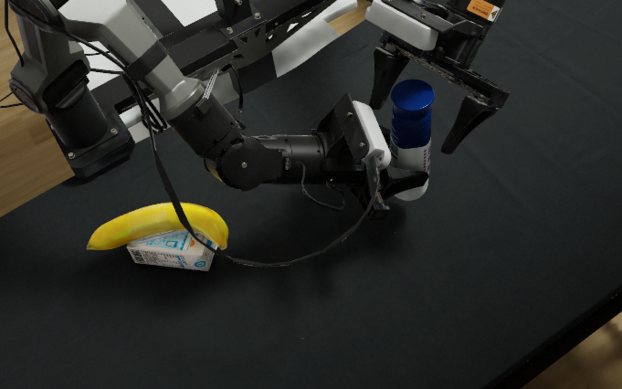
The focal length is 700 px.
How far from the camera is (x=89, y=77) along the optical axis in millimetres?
1355

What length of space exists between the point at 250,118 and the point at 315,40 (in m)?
0.327

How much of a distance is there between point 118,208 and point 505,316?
21.76 inches

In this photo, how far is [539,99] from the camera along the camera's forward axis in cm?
104.4

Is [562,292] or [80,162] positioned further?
[80,162]

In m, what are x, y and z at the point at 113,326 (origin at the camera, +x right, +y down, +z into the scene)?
(-0.253, 0.169, 0.901)

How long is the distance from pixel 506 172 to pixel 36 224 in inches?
26.47

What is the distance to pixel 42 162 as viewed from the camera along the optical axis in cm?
209.9

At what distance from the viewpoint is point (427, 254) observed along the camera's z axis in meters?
0.911

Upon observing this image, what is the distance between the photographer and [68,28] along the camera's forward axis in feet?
2.226

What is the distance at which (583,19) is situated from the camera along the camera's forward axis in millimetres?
1133

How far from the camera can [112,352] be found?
88.0 cm

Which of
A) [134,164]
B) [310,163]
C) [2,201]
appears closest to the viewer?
[310,163]

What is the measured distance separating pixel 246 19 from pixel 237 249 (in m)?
0.418

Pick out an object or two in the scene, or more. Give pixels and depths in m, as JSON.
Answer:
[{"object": "yellow banana", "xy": [116, 236], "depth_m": 0.901}]

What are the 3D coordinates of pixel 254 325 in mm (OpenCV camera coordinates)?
(-71, 164, 879)

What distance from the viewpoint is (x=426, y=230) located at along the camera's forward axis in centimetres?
93.2

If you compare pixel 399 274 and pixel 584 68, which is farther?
pixel 584 68
